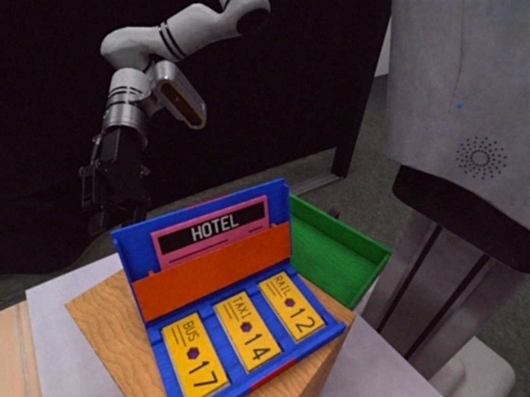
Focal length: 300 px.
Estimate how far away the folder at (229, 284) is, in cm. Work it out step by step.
Actual size ≈ 17.2 cm
Edges: (202, 203), (264, 384)
Size in pixels = √((264 - 202)² + (384 - 203)²) = 191 px
Depth = focal length × actual size / size in pixels = 300 × 17.2 / 191 = 27.0 cm
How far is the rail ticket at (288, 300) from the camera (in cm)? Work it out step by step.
Actual size ≈ 7.6 cm
Edges: (272, 277), (311, 333)
Size in pixels = √((311 - 272)² + (333 - 277)²) = 68 px
Depth = focal length × actual size / size in pixels = 300 × 7.6 / 68 = 33.5 cm
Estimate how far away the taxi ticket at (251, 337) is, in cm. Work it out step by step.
Actual size ≈ 7.6 cm
Edges: (231, 297), (264, 362)
Size in pixels = √((264 - 231)² + (362 - 297)²) = 73 px
Depth = focal length × actual size / size in pixels = 300 × 7.6 / 73 = 31.2 cm
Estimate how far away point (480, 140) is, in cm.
26.1
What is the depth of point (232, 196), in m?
0.303
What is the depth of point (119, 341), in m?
0.300
